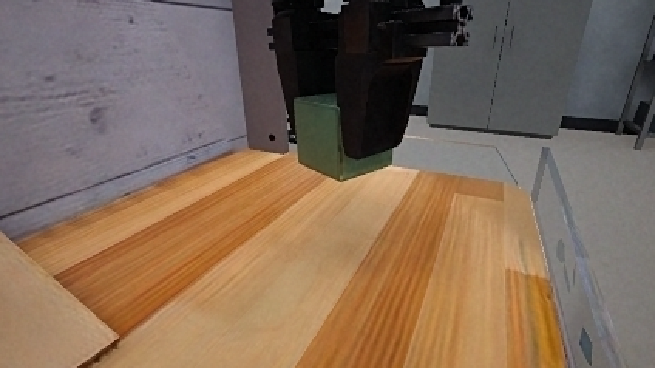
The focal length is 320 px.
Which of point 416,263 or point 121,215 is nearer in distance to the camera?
point 416,263

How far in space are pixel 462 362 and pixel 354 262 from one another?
61mm

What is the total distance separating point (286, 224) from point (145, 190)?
11.4 centimetres

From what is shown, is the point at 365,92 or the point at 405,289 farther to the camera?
the point at 405,289

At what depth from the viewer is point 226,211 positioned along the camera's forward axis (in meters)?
0.199

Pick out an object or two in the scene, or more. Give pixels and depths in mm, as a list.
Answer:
- green block (315,147): 126 mm

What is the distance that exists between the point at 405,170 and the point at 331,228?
0.104 metres

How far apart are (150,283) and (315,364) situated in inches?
3.24

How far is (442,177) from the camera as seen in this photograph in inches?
9.52

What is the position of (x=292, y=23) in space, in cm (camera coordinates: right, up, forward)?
(-1.3, 6.1, 12.1)

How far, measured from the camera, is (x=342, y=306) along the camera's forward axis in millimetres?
126

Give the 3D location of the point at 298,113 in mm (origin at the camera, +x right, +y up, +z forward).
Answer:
(-11, 29, 130)

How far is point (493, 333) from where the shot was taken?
112 millimetres

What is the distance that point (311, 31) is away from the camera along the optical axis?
12.5cm

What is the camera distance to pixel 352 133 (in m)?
0.108

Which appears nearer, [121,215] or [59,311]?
[59,311]

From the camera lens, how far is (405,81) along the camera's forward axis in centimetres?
11.3

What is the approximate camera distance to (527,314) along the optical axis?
4.70 inches
